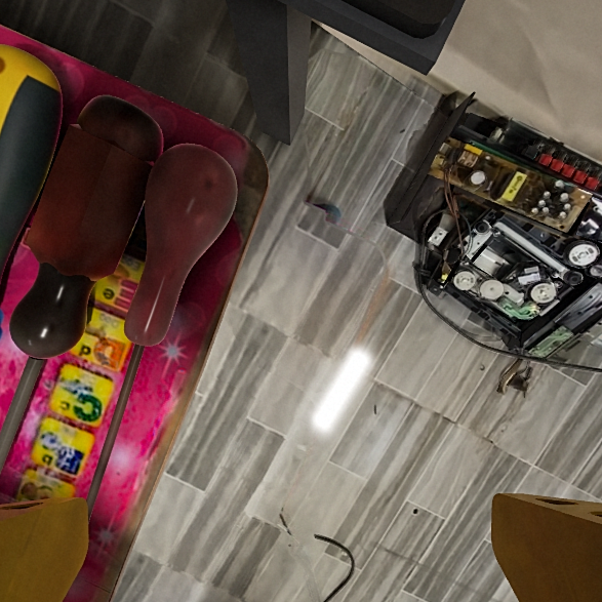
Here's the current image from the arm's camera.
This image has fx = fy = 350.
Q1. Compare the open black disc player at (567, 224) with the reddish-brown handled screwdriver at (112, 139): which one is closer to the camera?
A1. The reddish-brown handled screwdriver

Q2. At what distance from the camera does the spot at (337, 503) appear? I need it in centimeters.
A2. 52.5 cm

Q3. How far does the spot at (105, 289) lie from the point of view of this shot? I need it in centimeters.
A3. 17.7 cm

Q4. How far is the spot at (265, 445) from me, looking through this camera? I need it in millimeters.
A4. 511 mm

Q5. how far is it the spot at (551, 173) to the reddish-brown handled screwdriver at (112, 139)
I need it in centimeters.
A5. 45.3 cm

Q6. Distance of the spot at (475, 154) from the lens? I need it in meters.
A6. 0.390 m

